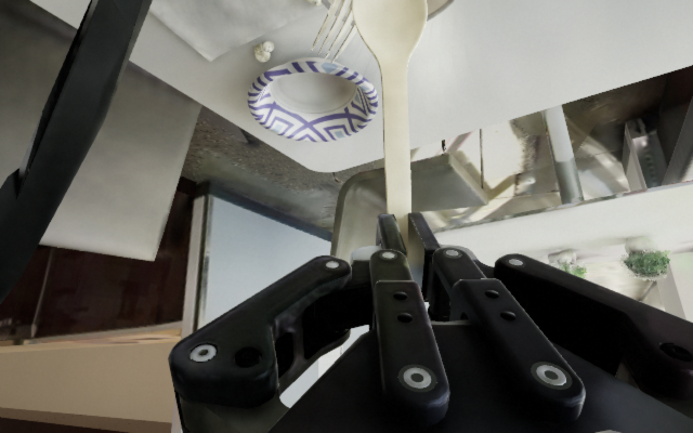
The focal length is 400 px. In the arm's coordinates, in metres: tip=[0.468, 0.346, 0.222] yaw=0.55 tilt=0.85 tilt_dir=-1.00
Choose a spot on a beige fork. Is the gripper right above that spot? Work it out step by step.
Beige fork: at (342, 13)
Where the gripper would land: above the image
Offset right in the image: about -0.019 m
Offset up in the image: about -0.012 m
Image right, in the arm's axes = (cos(yaw), sin(yaw)) = (cos(0.55), sin(0.55)) = (0.853, 0.523)
Image up, in the arm's axes = (-sin(yaw), cos(yaw)) = (-0.523, 0.853)
Move = offset right * image right + offset up * image up = -0.019 * (0.853, 0.523) + (-0.012) * (-0.523, 0.853) = (-0.010, -0.020) m
New position = tip + move = (0.468, 0.346) + (-0.010, -0.020) = (0.458, 0.326) m
Length of the move = sqrt((-0.010)^2 + (-0.020)^2) = 0.022 m
Lined up (within 0.02 m)? 0.022 >= 0.02, so no
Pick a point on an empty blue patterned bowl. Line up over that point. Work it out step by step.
Empty blue patterned bowl: at (323, 88)
Where the gripper would land: above the image
Offset right in the image: about -0.035 m
Offset up in the image: about -0.235 m
Image right, in the arm's axes = (cos(yaw), sin(yaw)) = (cos(0.55), sin(0.55)) = (0.853, 0.523)
Image up, in the arm's axes = (-sin(yaw), cos(yaw)) = (-0.523, 0.853)
Move = offset right * image right + offset up * image up = -0.035 * (0.853, 0.523) + (-0.235) * (-0.523, 0.853) = (0.093, -0.219) m
New position = tip + move = (0.468, 0.346) + (0.093, -0.219) = (0.561, 0.127) m
Length of the move = sqrt(0.093^2 + (-0.219)^2) = 0.238 m
Lined up before the move (within 0.02 m)? 0.238 >= 0.02, so no
